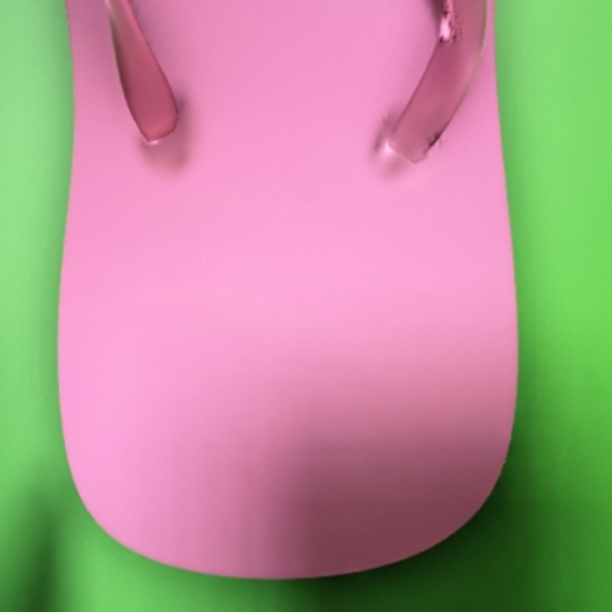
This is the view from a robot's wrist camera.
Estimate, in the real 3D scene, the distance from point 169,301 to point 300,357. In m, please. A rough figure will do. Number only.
0.02
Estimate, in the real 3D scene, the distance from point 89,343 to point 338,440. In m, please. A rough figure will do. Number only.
0.04
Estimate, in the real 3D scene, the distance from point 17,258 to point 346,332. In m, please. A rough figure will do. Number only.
0.06
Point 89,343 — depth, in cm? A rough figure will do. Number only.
17
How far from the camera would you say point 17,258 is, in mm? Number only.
181
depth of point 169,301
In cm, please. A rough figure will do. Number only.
17
